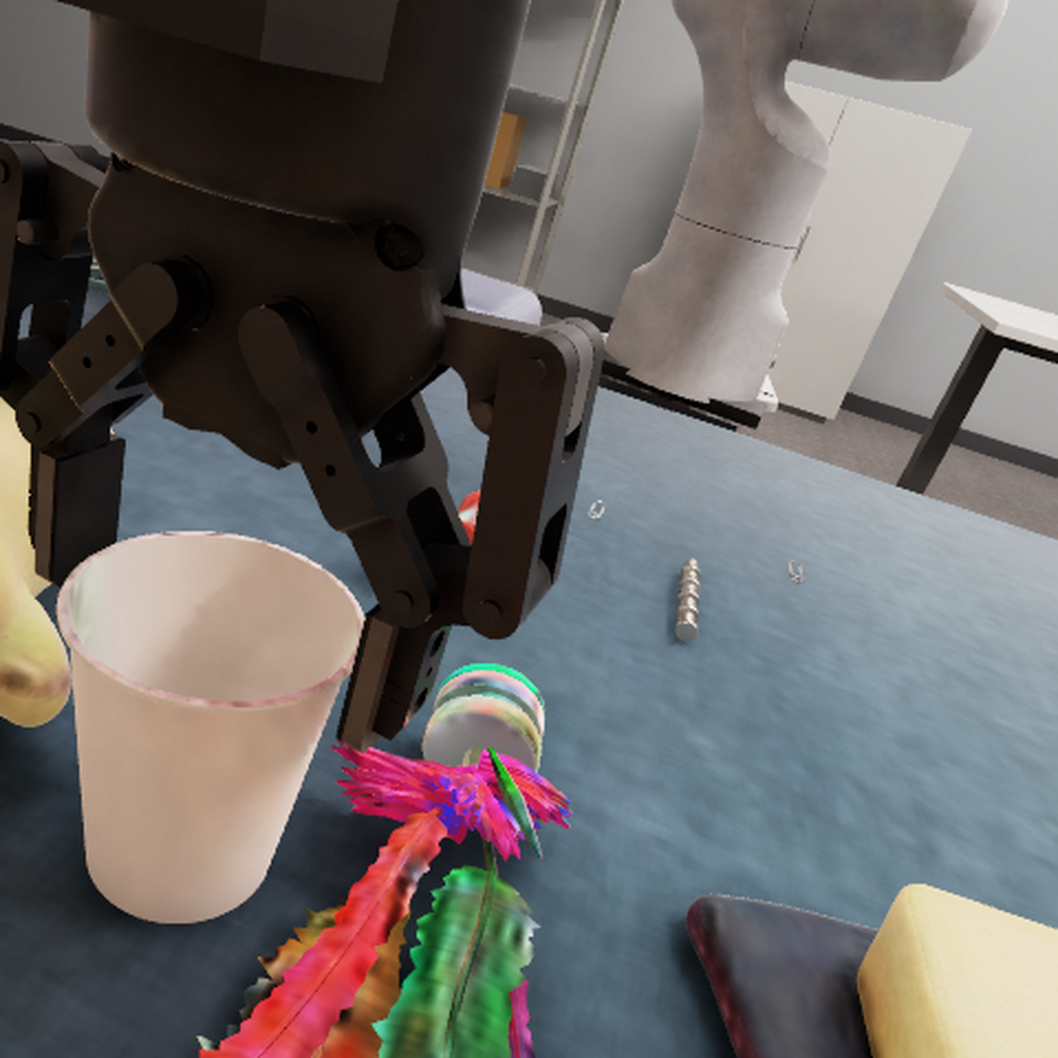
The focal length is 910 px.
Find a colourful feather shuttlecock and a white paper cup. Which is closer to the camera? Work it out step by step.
Colourful feather shuttlecock: at (470, 1008), depth ≈ 20.3 cm
White paper cup: at (173, 644), depth ≈ 26.2 cm
Depths: 20.3 < 26.2
Answer: colourful feather shuttlecock
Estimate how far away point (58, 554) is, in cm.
22.8
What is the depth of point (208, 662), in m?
0.27
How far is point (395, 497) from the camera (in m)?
0.18
